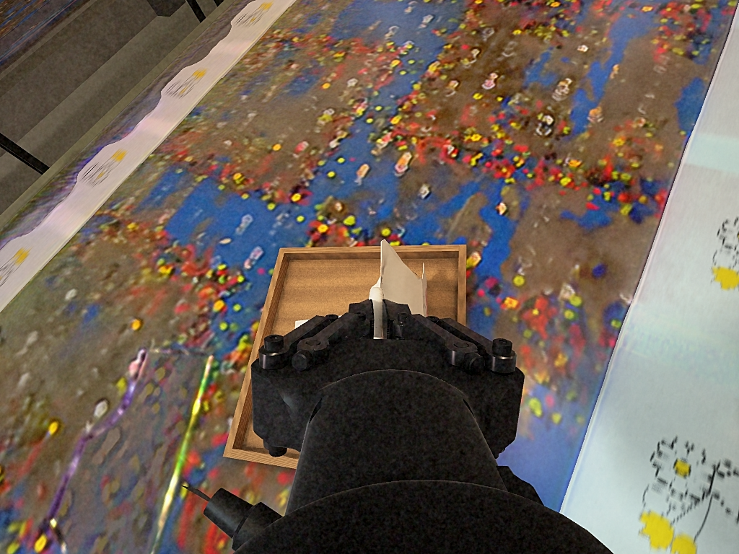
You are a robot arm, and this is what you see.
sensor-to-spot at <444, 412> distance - 7.8 cm
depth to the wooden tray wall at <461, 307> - 36.0 cm
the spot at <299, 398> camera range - 10.5 cm
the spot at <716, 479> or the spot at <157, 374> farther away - the spot at <157, 374>
